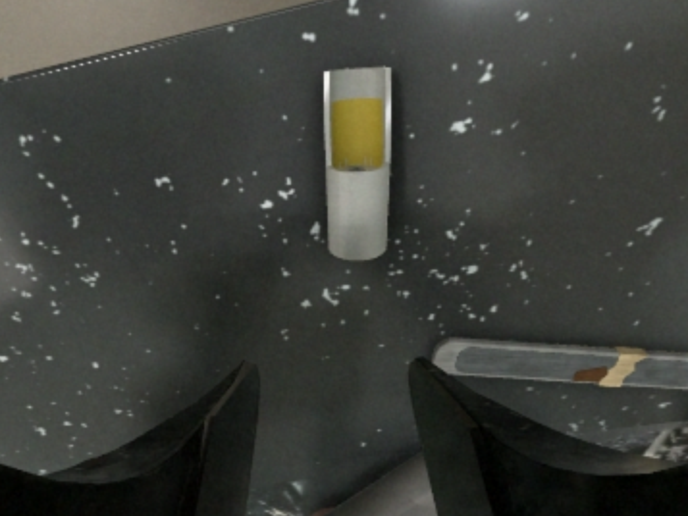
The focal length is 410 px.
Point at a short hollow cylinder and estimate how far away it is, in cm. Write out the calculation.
Pixel: (345, 104)
Edge pixels: (357, 67), (357, 259)
Size in pixels = 259 - 67 = 192 px
Physical size ≈ 6.1 cm
Depth = focal length × physical size / size in pixels = 410 × 6.1 / 192 = 13.0 cm
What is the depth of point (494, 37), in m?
0.125
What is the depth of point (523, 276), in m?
0.170
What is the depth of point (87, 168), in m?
0.149
